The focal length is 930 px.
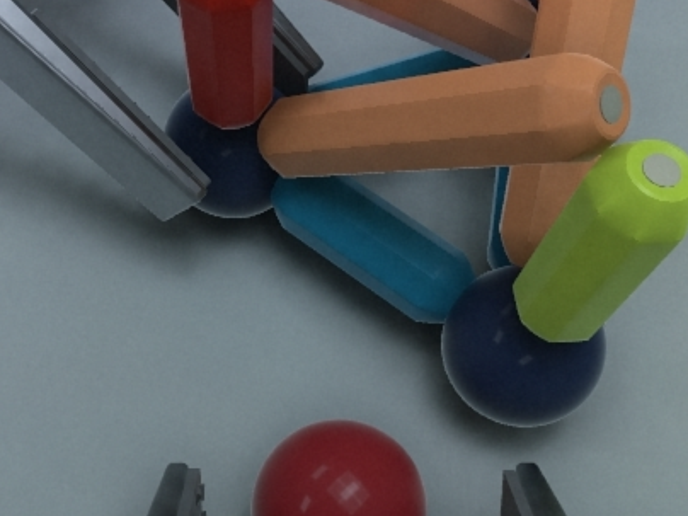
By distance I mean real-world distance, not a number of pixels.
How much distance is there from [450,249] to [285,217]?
0.038 meters

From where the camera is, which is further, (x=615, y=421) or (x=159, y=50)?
(x=159, y=50)

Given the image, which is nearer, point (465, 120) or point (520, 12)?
point (465, 120)

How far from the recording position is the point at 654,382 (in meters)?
0.213

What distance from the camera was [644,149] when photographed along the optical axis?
0.140 m

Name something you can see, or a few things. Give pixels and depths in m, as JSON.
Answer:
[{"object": "orange stick", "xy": [428, 111], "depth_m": 0.161}, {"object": "red stick", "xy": [217, 74], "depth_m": 0.177}, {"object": "yellow green stick", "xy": [646, 201], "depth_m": 0.136}, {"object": "blue stick", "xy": [363, 235], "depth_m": 0.200}]

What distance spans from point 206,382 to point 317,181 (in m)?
0.052

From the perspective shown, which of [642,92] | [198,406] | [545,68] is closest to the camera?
[545,68]

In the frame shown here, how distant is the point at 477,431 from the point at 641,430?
0.119 ft

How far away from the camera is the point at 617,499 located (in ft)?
0.654

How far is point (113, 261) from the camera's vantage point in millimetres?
223

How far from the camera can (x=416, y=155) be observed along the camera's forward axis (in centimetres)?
16.8

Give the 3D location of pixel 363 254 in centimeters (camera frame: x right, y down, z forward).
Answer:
(0.4, -0.1, 20.0)

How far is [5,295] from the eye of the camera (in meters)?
0.218

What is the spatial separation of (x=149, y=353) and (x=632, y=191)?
0.391ft

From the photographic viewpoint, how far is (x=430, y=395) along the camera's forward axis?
0.209 metres

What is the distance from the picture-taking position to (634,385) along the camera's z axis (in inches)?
8.35

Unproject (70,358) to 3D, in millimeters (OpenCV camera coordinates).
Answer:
(-63, 23, 211)
